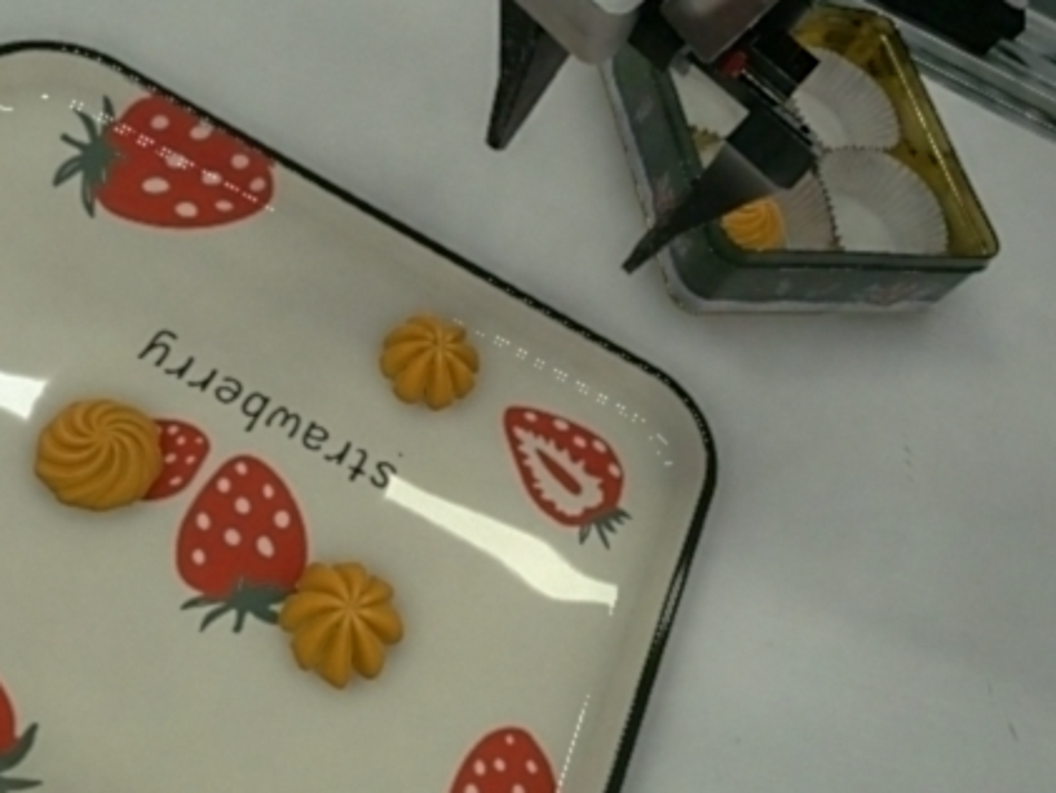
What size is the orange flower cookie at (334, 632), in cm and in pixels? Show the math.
True size ~ 4.0 cm
Edge pixels: (311, 669), (372, 574)
Size in pixels = sqrt((372 - 311)**2 + (669 - 574)**2) = 113 px
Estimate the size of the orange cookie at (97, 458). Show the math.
True size ~ 4.0 cm
Edge pixels: (97, 399), (97, 511)
Size in pixels = 511 - 399 = 112 px
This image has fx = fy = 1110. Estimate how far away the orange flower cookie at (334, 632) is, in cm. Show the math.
Depth = focal length * true size / size in pixels = 1110 * 4.0 / 113 = 39.3 cm
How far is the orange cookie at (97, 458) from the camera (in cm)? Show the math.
Depth = focal length * true size / size in pixels = 1110 * 4.0 / 112 = 39.6 cm
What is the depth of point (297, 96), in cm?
52.6
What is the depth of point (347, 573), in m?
0.402
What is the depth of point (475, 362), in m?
0.472
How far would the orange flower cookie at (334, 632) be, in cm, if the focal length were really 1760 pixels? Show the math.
Depth = focal length * true size / size in pixels = 1760 * 4.0 / 113 = 62.3 cm
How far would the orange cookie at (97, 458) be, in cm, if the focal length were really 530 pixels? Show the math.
Depth = focal length * true size / size in pixels = 530 * 4.0 / 112 = 18.9 cm
